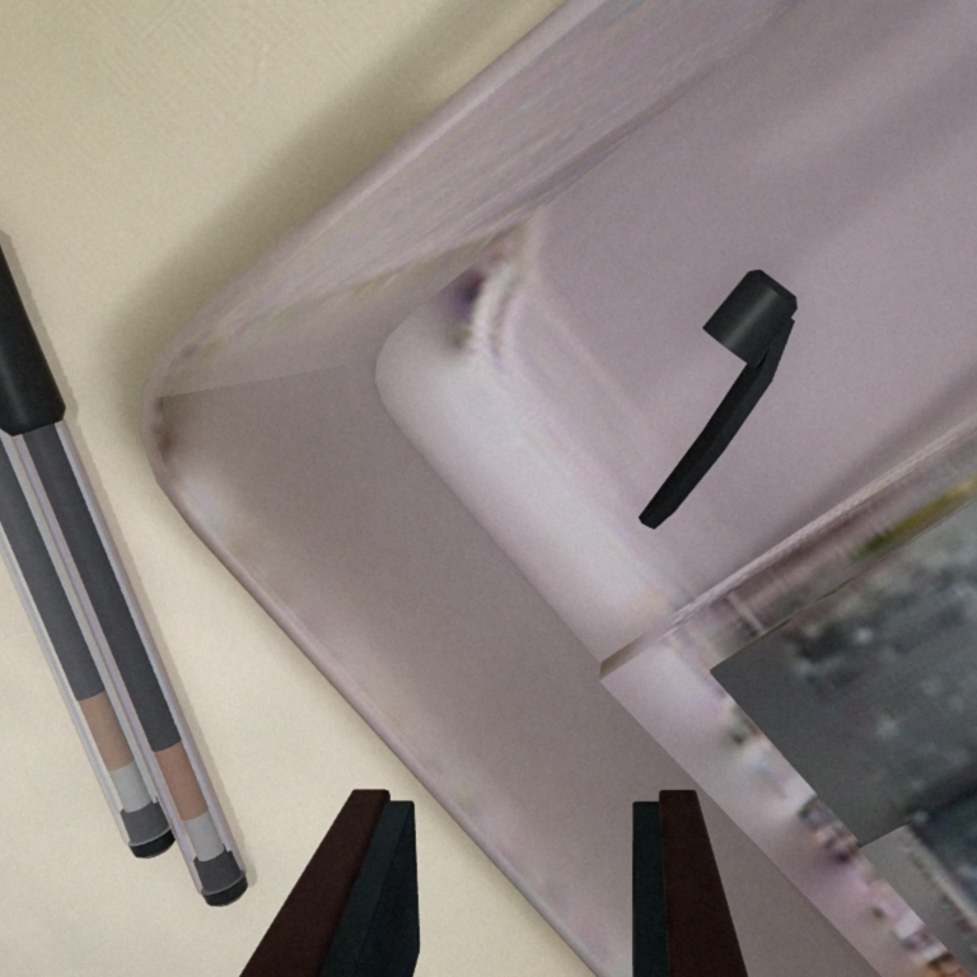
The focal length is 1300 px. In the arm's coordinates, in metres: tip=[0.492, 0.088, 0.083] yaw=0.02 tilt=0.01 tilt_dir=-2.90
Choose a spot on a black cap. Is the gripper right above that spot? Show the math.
Black cap: at (770, 322)
Spot straight below the gripper: (568, 607)
Error right in the image: about 0.035 m
Error up in the image: about 0.054 m
Image right, in the arm's axes = (cos(yaw), sin(yaw)) = (cos(0.02), sin(0.02)) = (1.000, 0.020)
Image up, in the arm's axes = (-sin(yaw), cos(yaw)) = (-0.020, 1.000)
Move = error right * image right + error up * image up = 0.035 * (1.000, 0.020) + 0.054 * (-0.020, 1.000) = (0.034, 0.055) m
New position = tip + move = (0.492, 0.088) + (0.034, 0.055) = (0.526, 0.143) m
Length of the move = sqrt(0.034^2 + 0.055^2) = 0.065 m
Lined up (within 0.02 m)? 0.065 >= 0.02, so no
